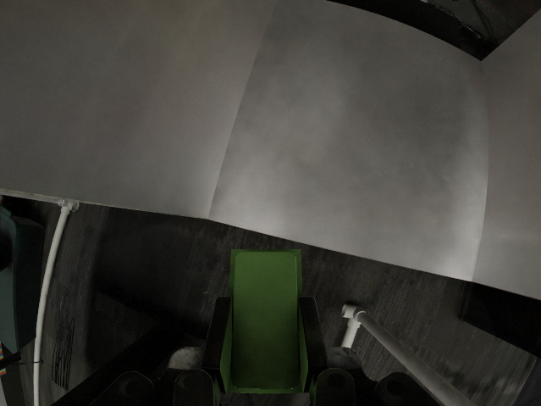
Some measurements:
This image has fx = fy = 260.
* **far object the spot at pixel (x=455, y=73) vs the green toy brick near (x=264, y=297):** the spot at pixel (x=455, y=73)
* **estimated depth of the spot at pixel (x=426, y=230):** 8.7in
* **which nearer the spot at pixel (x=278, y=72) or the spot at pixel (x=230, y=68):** the spot at pixel (x=230, y=68)
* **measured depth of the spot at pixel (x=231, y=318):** 3.9in
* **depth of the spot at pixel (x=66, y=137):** 2.3in
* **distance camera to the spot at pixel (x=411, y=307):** 28.8in
